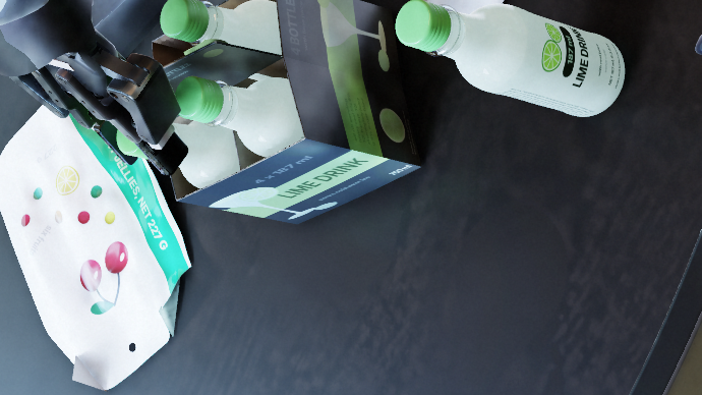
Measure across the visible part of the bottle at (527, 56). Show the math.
Real size ≈ 4.7 cm
Edges: (514, 97), (541, 16)
Size in pixels = √((541 - 514)² + (97 - 16)²) = 85 px
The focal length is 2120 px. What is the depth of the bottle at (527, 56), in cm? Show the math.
Distance from the camera = focal length · real size / size in pixels = 2120 · 4.7 / 85 = 117.2 cm
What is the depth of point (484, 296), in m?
1.280
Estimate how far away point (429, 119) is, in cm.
132.7
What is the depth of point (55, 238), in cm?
154.1
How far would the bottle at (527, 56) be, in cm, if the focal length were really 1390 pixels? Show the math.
Distance from the camera = focal length · real size / size in pixels = 1390 · 4.7 / 85 = 76.9 cm
